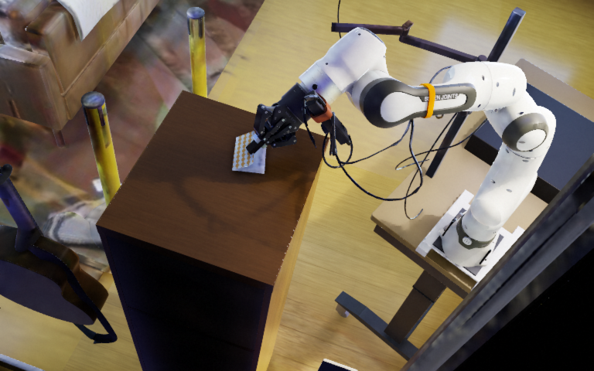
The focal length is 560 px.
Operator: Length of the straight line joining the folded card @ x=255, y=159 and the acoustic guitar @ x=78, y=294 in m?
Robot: Roughly 0.83 metres.
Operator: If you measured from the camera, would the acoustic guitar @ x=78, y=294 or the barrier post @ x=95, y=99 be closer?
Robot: The acoustic guitar is closer to the camera.
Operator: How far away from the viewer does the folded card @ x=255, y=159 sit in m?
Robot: Around 1.22 metres.
